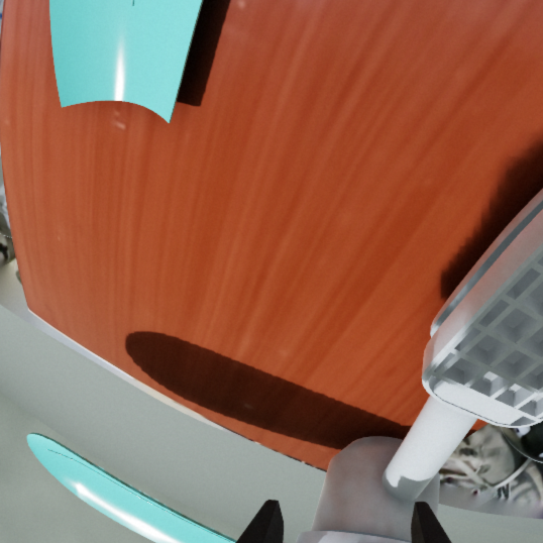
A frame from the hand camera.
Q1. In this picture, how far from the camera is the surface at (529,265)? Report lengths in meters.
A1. 0.092 m.

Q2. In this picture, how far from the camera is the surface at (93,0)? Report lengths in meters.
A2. 0.120 m.

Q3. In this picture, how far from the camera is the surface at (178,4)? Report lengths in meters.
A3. 0.115 m.

